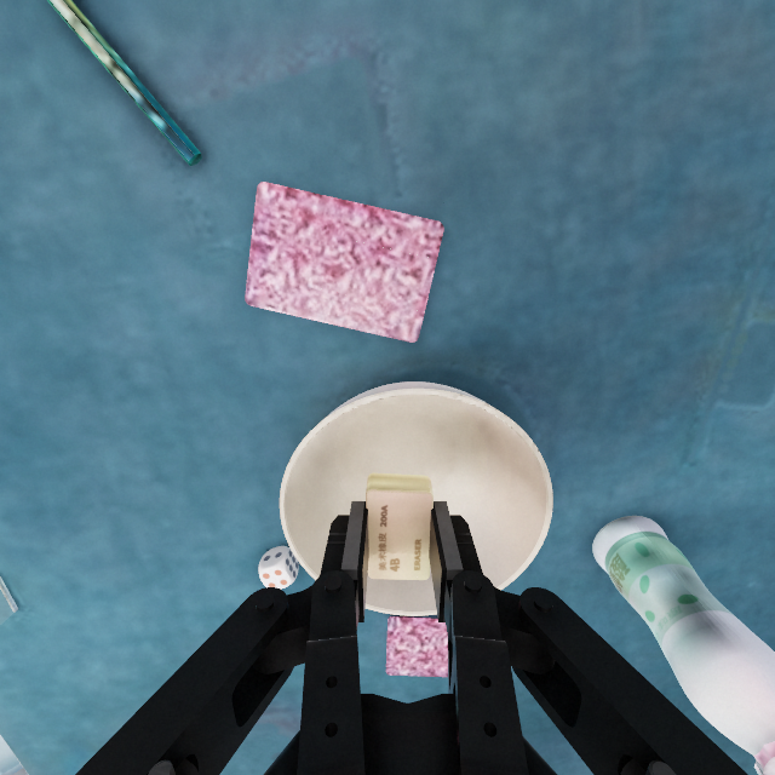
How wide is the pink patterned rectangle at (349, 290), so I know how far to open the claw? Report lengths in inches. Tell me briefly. About 2.2 inches across.
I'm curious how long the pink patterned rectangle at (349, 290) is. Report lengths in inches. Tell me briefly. Estimated 3.4 inches.
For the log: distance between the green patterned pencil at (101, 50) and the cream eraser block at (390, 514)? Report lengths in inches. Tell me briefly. Somewhere around 8.3 inches.
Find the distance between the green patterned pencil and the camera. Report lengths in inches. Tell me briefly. The camera is 6.1 inches from the green patterned pencil.
